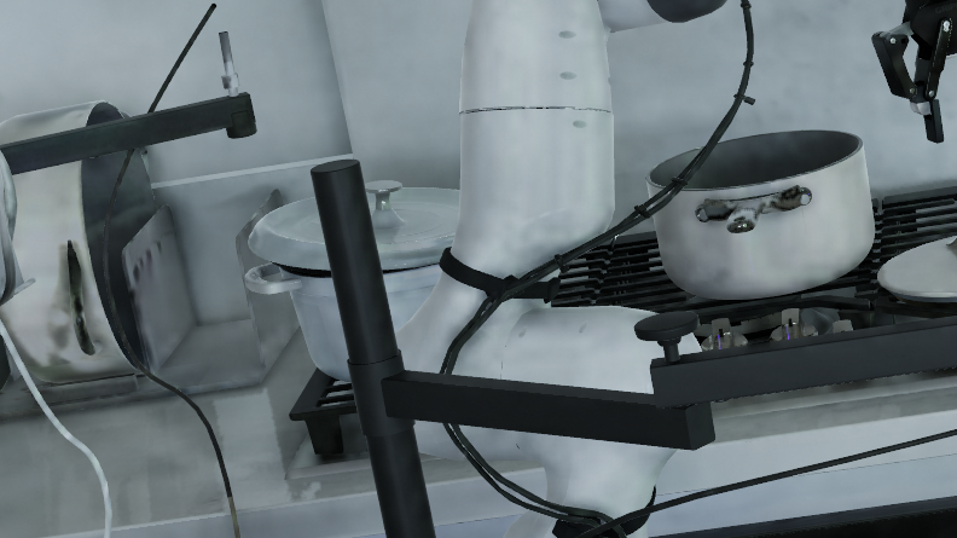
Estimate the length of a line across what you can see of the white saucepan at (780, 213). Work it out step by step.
Physical span ≈ 19.5 cm
Endpoints: (656, 231), (871, 200)
Span in the image = √((871 − 656)² + (231 − 200)²) = 217 px
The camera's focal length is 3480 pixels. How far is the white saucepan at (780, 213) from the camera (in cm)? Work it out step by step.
Distance = focal length × physical span ÷ span in the image = 3480 × 19.5 ÷ 217 = 312.7 cm
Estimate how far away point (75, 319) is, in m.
3.210
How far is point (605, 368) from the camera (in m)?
2.422
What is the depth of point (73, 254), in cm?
321.9
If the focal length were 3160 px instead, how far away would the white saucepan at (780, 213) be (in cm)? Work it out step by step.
Distance = focal length × physical span ÷ span in the image = 3160 × 19.5 ÷ 217 = 284.0 cm
